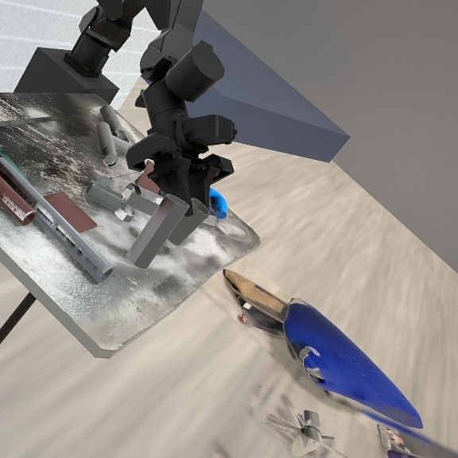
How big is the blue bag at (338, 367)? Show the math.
True size ≈ 34.5 cm
Edge pixels: (286, 317), (393, 419)
Size in the image = √((393 − 286)² + (419 − 317)²) = 148 px
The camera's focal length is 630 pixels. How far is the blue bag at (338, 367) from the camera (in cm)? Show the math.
Depth = focal length × true size / size in the image = 630 × 34.5 / 148 = 146.9 cm
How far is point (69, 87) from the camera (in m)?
1.26
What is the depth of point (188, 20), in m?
0.95
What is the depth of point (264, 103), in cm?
258.8
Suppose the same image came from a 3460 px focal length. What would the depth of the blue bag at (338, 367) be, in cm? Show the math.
Depth = focal length × true size / size in the image = 3460 × 34.5 / 148 = 806.6 cm
